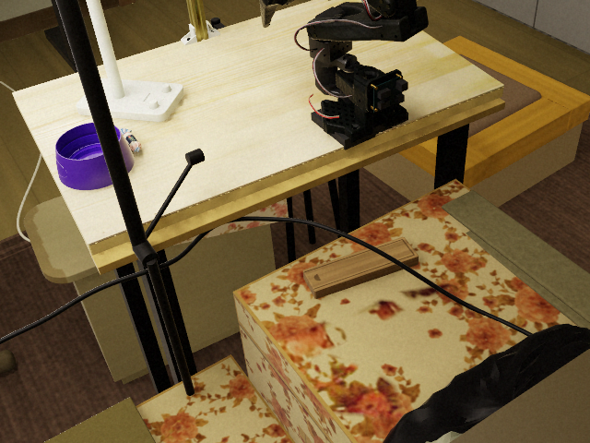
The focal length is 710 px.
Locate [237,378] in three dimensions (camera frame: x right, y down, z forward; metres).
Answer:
(-0.080, 0.220, 0.994)

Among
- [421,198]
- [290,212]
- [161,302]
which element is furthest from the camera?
[290,212]

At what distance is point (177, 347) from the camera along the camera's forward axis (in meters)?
0.89

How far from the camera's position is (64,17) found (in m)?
0.61

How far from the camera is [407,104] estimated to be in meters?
0.95

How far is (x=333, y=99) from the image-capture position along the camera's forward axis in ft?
3.20

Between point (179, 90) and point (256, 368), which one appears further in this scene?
point (179, 90)

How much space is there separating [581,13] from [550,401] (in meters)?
2.09

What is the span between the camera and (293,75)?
1.03m

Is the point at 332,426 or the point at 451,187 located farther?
the point at 451,187

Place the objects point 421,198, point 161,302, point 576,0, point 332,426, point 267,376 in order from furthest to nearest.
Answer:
point 576,0
point 421,198
point 267,376
point 161,302
point 332,426

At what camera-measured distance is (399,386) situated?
0.76 m

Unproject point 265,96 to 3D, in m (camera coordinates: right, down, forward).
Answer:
(-0.041, -0.174, 0.993)

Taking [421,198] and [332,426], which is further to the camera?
[421,198]

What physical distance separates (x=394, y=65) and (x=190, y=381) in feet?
1.74

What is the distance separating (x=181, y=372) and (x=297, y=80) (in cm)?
43.5

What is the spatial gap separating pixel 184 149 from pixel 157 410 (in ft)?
1.16

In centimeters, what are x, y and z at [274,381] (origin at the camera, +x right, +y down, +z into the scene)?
(-2.6, 19.8, 88.0)

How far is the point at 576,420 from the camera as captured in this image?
1.655 feet

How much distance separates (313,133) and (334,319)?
0.803 feet

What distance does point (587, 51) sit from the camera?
2.34 meters

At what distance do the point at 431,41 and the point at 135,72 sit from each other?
44.8 cm

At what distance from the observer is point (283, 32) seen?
3.716 ft
